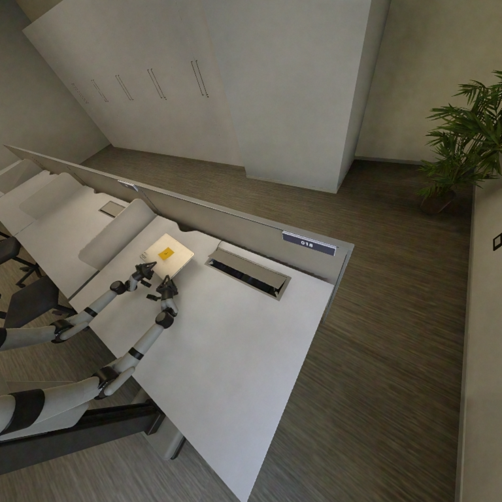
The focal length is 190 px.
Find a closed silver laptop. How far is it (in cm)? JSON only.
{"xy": [166, 265], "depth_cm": 106.3}
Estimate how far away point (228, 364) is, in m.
0.790
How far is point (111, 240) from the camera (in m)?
1.287
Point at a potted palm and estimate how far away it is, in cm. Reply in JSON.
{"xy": [494, 138], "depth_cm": 92.1}
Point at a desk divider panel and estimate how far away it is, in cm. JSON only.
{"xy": [97, 250], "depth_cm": 123.4}
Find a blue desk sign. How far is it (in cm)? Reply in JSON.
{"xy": [310, 243], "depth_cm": 75.2}
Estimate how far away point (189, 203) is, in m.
1.087
